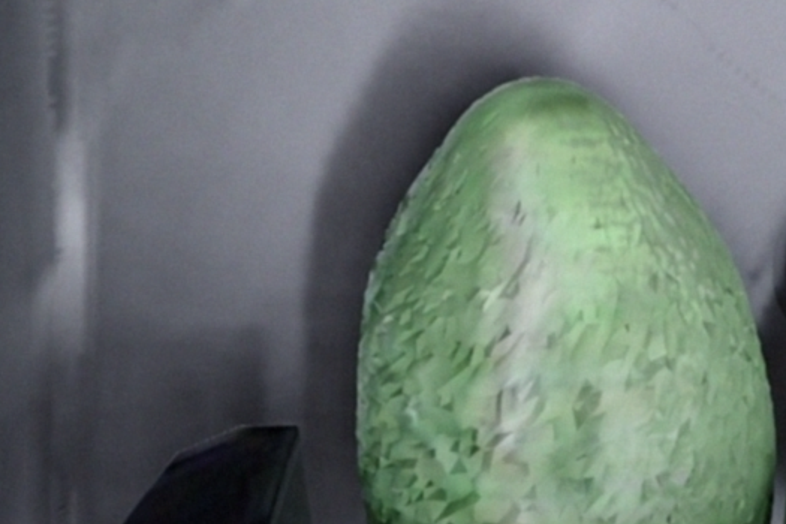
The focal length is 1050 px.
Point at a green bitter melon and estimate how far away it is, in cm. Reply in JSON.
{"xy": [493, 331], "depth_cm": 8.2}
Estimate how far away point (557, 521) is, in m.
0.086
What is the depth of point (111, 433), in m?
0.130
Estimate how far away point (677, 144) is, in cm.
11.5
